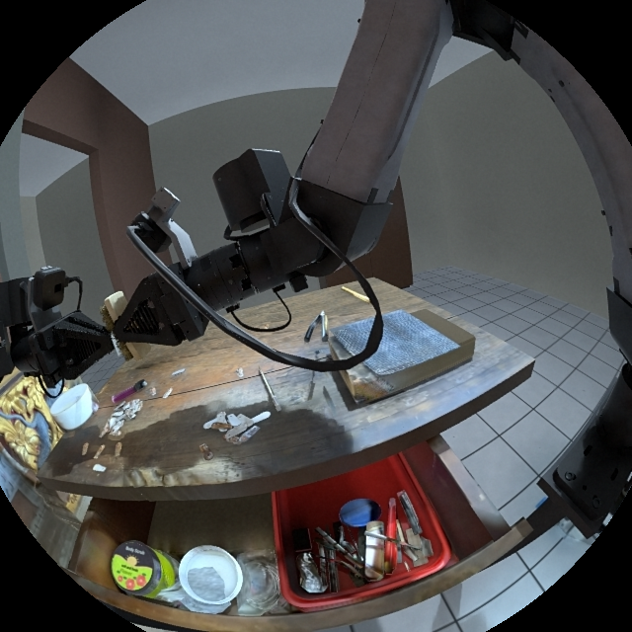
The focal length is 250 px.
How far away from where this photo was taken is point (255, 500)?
1.045 feet

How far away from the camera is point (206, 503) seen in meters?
0.311

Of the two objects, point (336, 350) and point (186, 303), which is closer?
point (186, 303)

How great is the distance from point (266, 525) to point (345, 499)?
12.8cm

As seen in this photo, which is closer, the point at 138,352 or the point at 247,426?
the point at 138,352

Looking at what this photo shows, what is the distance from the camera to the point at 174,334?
0.192m

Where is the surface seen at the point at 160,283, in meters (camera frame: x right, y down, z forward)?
(-0.121, -0.025, 0.165)

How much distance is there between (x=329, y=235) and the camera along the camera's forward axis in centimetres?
15.0

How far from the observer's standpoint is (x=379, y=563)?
0.180m

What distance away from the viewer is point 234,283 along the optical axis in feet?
0.671

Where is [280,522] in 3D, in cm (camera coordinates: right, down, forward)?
(-4.8, 28.6, 25.5)

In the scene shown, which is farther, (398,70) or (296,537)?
(296,537)

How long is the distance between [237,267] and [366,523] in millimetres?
350

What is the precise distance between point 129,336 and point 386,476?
39.7 cm

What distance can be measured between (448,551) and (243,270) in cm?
38.5

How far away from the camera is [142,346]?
21.9 centimetres

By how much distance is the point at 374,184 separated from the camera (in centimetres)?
13.3
